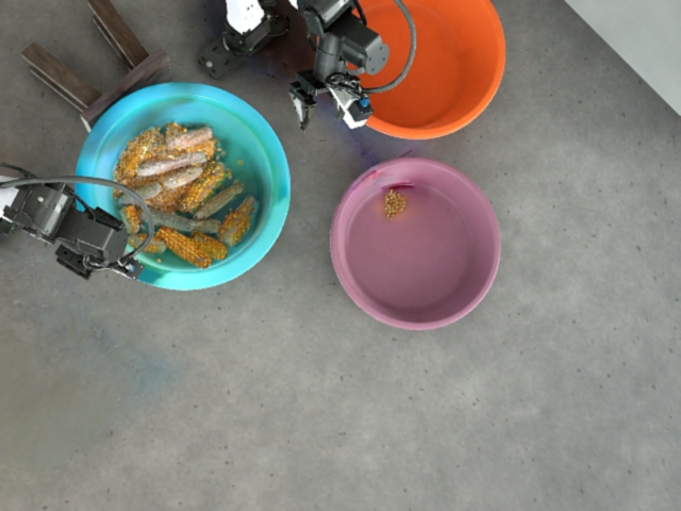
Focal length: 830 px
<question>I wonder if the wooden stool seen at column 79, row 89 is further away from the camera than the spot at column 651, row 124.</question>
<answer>no</answer>
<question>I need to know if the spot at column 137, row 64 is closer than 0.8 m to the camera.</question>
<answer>no</answer>
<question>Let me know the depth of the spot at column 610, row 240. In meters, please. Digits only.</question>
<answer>1.93</answer>
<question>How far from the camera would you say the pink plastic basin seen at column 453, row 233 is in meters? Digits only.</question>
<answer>1.87</answer>
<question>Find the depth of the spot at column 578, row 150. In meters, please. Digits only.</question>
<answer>1.95</answer>
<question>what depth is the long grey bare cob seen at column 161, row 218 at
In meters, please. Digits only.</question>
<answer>1.72</answer>
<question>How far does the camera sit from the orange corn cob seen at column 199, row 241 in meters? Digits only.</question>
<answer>1.74</answer>
